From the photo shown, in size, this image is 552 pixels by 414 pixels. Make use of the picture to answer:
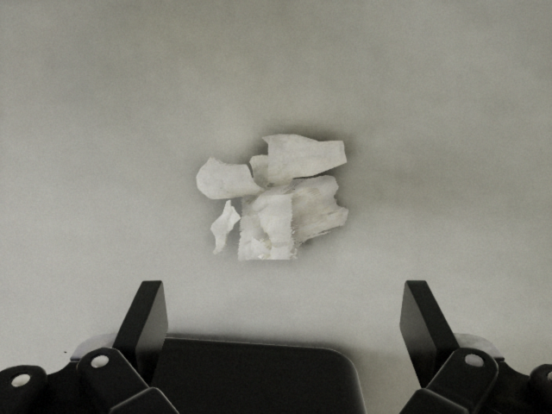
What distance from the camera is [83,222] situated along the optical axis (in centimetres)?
24.6

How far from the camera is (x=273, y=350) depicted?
0.28m

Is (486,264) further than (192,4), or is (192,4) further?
(486,264)

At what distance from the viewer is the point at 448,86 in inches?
8.27

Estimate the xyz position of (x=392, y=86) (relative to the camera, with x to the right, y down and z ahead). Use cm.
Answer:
(5.1, -5.3, 21.0)

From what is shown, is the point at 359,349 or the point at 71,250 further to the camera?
the point at 359,349

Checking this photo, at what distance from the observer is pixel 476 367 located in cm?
12.4

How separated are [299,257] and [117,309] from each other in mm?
111

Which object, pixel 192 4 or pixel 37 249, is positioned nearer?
pixel 192 4

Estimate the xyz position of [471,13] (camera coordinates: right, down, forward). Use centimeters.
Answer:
(7.9, -7.9, 19.4)

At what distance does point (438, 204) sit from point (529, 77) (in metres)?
0.07

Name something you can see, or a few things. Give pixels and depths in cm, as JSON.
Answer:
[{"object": "white scraps", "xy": [281, 224], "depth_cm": 21.8}]

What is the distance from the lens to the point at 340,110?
21.6cm

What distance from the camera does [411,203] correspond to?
241 mm

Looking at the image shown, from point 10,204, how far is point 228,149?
11.5 cm

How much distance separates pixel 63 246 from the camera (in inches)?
9.99

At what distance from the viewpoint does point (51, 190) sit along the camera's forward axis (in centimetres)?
23.6

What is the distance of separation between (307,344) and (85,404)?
0.606 feet
